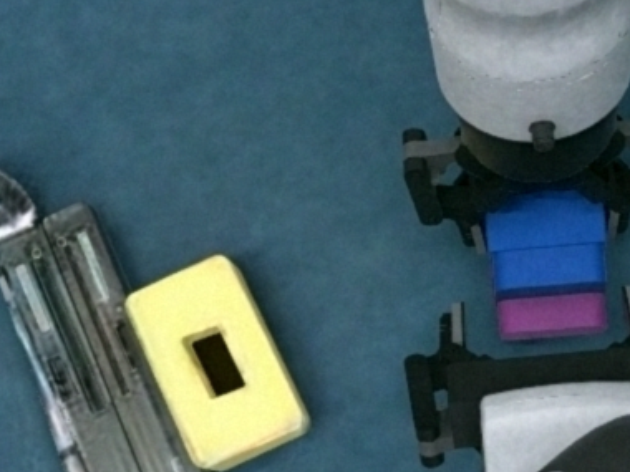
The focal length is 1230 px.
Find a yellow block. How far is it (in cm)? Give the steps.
Position in the image: (179, 323)
Edge pixels: (174, 273), (258, 455)
Size in pixels = sqrt((258 - 174)^2 + (455 - 273)^2) = 200 px
Real size ≈ 11.5 cm
Depth = focal length * real size / size in pixels = 1230 * 11.5 / 200 = 70.7 cm
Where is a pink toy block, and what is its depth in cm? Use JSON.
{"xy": [569, 322], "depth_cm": 66.6}
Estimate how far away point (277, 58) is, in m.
0.77
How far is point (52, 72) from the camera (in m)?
0.78
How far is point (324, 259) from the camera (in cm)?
73.7
